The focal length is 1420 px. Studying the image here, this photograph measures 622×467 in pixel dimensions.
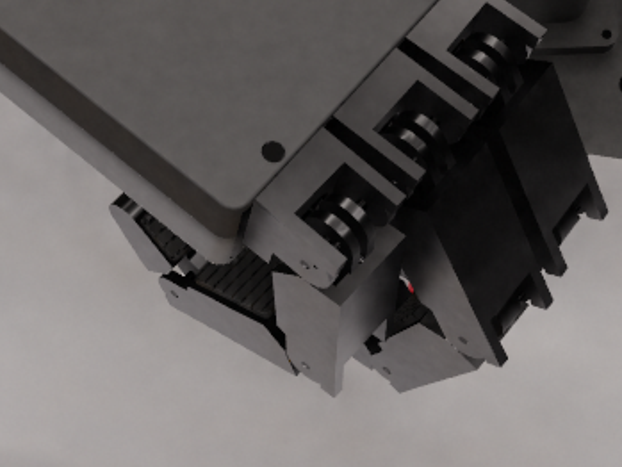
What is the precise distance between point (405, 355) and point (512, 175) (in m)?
0.070

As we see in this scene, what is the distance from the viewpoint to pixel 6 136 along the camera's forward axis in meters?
0.553

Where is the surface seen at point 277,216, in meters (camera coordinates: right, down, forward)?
(-0.008, -0.004, 0.316)

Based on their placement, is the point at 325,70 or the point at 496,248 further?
the point at 496,248

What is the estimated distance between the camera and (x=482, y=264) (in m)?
0.352

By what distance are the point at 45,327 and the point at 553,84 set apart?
0.249m

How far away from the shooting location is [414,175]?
0.325 meters

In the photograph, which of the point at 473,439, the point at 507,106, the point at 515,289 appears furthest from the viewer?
the point at 473,439

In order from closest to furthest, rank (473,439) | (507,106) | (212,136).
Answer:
(212,136)
(507,106)
(473,439)

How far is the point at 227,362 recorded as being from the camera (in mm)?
530

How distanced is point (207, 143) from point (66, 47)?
4.0 centimetres

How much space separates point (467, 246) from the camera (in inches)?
13.64

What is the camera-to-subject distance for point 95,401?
526 mm

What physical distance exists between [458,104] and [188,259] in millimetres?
101

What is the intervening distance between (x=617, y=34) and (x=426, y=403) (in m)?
0.454

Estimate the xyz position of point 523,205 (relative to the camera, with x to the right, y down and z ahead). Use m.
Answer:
(0.054, -0.007, 0.363)

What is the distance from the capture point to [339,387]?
37.0cm

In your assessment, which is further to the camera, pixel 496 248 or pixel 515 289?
pixel 515 289

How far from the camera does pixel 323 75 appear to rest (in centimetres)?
33.0

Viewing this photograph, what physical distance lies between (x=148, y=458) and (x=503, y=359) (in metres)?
0.196

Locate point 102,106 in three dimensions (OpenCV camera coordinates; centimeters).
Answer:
(-4.7, -2.9, 31.9)

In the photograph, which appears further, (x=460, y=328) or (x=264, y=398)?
(x=264, y=398)

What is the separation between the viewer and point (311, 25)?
0.335m
